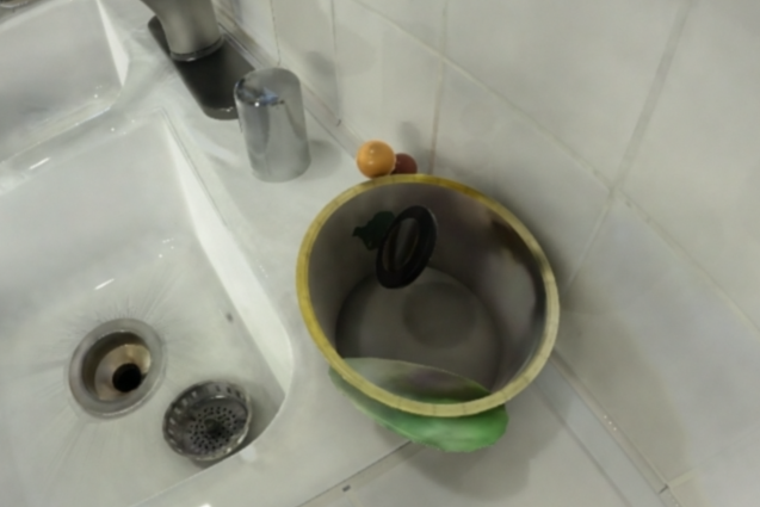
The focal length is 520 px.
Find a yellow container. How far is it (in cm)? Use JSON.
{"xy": [449, 317], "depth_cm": 28.1}
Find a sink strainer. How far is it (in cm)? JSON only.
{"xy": [208, 416], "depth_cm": 44.7}
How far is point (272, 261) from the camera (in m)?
0.316
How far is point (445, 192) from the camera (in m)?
0.261
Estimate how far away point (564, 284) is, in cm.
23.6
